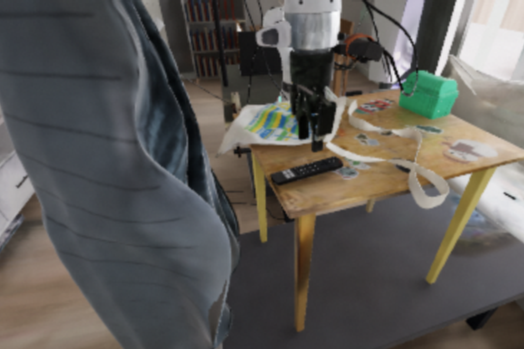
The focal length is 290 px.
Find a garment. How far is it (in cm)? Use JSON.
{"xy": [104, 98], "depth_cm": 33.7}
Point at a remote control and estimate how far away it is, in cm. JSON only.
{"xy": [284, 175], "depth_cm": 59.1}
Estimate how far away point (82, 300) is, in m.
1.480
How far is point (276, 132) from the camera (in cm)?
76.6
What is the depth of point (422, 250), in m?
1.143
